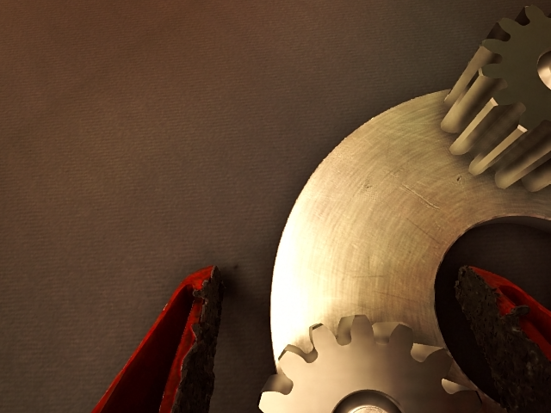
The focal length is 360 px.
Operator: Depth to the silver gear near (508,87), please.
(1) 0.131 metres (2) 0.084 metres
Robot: (2) 0.084 metres
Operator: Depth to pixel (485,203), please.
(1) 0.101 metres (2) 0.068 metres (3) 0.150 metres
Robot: (1) 0.101 metres
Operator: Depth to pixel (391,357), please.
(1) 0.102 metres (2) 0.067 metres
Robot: (2) 0.067 metres
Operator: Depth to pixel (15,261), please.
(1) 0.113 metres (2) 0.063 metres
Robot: (1) 0.113 metres
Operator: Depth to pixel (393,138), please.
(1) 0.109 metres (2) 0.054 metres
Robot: (1) 0.109 metres
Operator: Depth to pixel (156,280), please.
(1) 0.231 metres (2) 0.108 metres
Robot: (2) 0.108 metres
